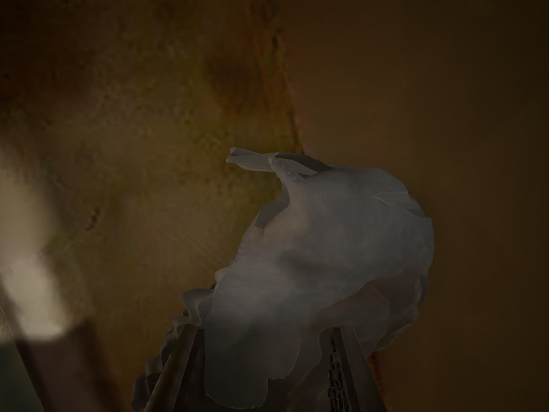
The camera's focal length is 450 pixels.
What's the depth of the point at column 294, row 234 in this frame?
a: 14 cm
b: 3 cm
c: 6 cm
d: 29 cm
a
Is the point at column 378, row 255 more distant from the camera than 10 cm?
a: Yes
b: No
a
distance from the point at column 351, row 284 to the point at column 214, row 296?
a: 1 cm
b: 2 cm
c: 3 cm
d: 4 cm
d
